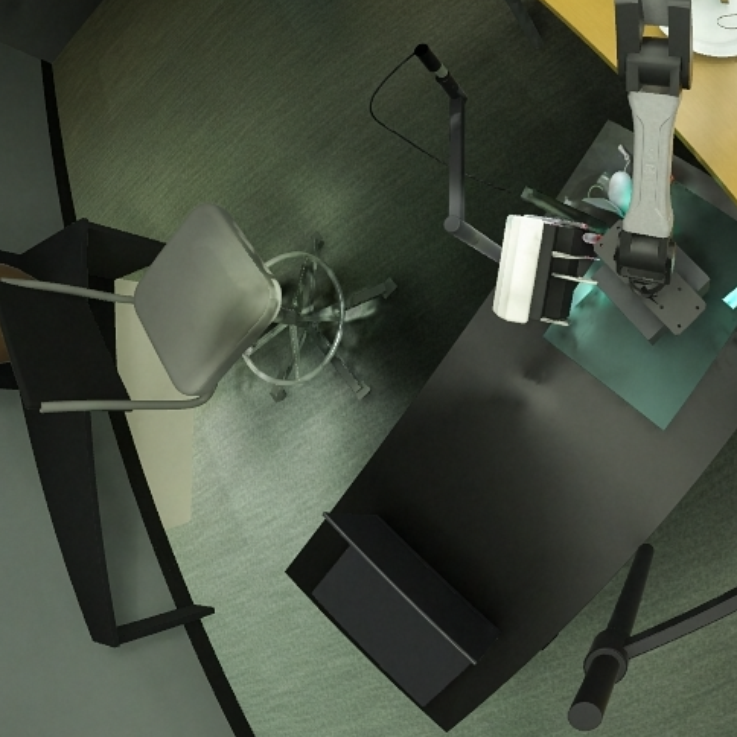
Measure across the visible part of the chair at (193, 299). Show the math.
Real span ≈ 56.1 cm
Opposite edges: (189, 213), (199, 406)
Apparent span = √((199 - 189)² + (406 - 213)²) = 193 px
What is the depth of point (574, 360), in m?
1.059
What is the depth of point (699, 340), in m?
0.954
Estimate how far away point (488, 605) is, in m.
1.084
